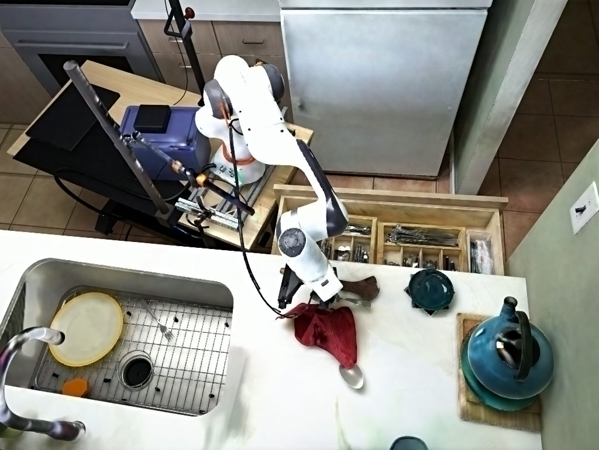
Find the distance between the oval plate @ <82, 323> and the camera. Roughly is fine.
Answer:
1.6 metres
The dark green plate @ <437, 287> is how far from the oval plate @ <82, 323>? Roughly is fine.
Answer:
1.2 metres
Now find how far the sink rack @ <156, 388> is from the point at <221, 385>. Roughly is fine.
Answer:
0.2 metres
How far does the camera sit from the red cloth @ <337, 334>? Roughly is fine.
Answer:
1.3 metres
